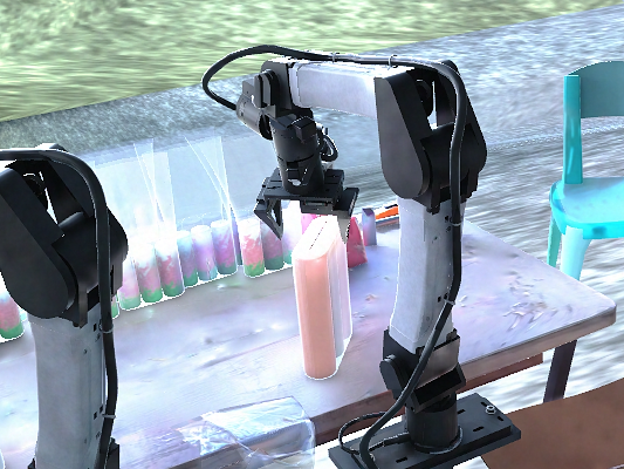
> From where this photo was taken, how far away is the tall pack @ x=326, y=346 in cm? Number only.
113.7
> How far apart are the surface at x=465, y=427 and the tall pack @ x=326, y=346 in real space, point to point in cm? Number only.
23.4
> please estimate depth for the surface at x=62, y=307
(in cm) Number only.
65.0
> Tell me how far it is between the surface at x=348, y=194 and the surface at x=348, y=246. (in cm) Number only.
37.0
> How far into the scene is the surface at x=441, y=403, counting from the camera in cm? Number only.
94.4
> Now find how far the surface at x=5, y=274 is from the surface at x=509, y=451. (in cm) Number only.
86.2
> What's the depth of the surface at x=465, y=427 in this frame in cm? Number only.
99.9
